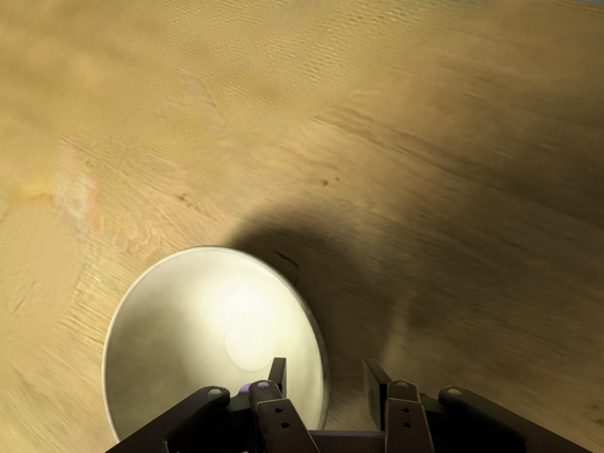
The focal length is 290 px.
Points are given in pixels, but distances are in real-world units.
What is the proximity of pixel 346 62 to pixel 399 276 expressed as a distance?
0.184 m

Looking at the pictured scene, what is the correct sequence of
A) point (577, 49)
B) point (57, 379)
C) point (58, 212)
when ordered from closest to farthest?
point (577, 49)
point (57, 379)
point (58, 212)

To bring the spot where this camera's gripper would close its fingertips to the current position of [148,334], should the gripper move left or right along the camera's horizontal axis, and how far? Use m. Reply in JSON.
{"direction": "left", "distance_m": 0.126}

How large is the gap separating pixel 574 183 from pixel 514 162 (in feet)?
0.128

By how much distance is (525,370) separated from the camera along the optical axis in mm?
192

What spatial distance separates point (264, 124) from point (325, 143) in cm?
6.0

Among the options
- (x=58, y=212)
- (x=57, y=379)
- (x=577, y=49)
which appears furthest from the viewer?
(x=58, y=212)

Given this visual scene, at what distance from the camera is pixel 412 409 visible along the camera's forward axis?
93 millimetres

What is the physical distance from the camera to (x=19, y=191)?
0.326 meters

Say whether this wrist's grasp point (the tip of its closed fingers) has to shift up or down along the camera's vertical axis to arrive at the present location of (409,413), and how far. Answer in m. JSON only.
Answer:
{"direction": "up", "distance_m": 0.027}

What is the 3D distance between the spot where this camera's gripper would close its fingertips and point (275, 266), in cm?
10.0

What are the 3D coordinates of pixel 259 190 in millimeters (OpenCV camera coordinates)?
(-38, -32, 254)

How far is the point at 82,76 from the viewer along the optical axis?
0.322m

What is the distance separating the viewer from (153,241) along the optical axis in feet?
0.902

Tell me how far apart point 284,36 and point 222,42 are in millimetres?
63

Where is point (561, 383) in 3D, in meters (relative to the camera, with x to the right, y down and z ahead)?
(0.168, 0.101, 0.186)

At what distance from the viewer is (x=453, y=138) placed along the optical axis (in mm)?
219

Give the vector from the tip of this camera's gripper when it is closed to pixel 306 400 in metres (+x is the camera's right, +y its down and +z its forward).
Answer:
(-0.010, 0.032, 0.028)

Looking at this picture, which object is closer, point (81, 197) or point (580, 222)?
point (580, 222)

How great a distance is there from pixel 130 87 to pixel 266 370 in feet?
1.018

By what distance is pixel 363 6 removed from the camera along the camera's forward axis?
0.249 metres

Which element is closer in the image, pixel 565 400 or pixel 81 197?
pixel 565 400

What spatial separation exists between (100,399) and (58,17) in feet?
1.402

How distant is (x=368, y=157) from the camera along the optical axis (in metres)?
0.233

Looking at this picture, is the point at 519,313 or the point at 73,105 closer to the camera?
the point at 519,313

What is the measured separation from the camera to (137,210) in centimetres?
28.3

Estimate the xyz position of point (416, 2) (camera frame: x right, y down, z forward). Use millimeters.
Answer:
(94, -184, 238)
